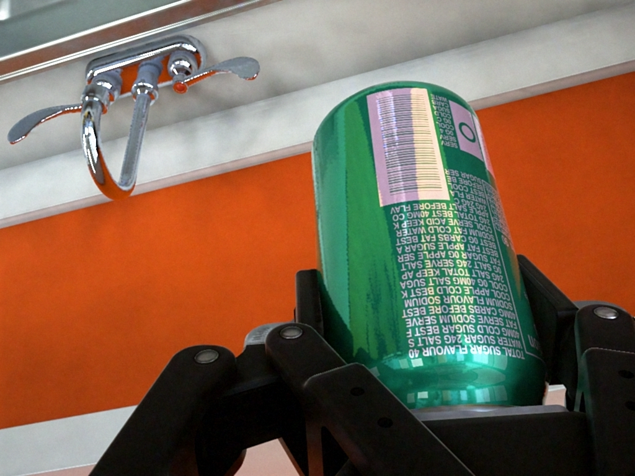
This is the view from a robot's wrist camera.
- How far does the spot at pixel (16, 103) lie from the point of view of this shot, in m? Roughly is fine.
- The distance from the camera to the spot at pixel (16, 103) is 0.70 metres.
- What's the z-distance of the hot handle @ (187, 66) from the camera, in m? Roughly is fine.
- From where the picture was taken, the hot handle @ (187, 66) is about 0.64 metres away.
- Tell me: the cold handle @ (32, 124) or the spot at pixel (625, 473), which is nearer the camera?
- Between the spot at pixel (625, 473) and the cold handle @ (32, 124), the nearer to the camera turns out to be the spot at pixel (625, 473).
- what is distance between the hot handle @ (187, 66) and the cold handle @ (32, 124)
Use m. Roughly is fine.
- The 3D distance between the hot handle @ (187, 66) and the cold handle @ (32, 124) comes to 0.19 metres.
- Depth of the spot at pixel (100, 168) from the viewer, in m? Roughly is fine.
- Seen from the camera, the spot at pixel (100, 168) lies at a depth of 0.48 metres.
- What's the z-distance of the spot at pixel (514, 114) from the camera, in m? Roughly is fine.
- In camera coordinates, the spot at pixel (514, 114) has a depth of 0.62 metres.
